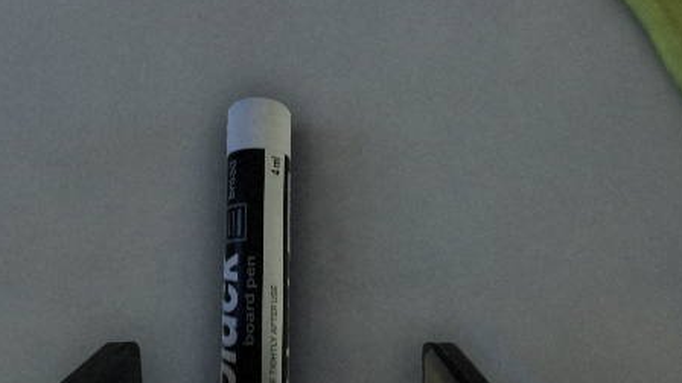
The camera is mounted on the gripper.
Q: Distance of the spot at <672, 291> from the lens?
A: ~11.6 cm
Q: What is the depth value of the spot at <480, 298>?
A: ~10.8 cm
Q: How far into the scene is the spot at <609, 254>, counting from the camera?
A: ~11.7 cm
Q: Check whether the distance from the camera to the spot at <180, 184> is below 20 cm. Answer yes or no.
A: yes
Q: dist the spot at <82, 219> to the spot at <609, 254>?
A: ~15.3 cm
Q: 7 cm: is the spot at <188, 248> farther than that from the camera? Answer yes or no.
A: yes
